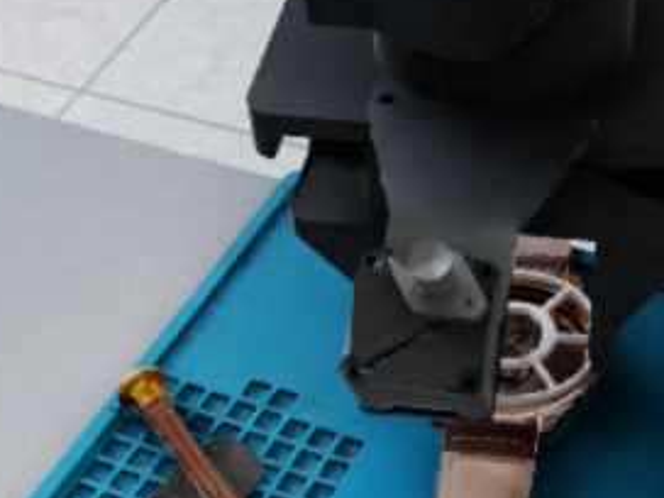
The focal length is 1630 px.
point (474, 350) depth (from camera) (millimetres): 283
real distance point (399, 386) to the white plastic spacer ring near (552, 338) (millimetres): 148
camera range to the white plastic spacer ring near (552, 338) (millimetres): 426
point (626, 479) range from camera (millimetres): 407
point (399, 386)/point (557, 74) farther from lens: point (557, 74)
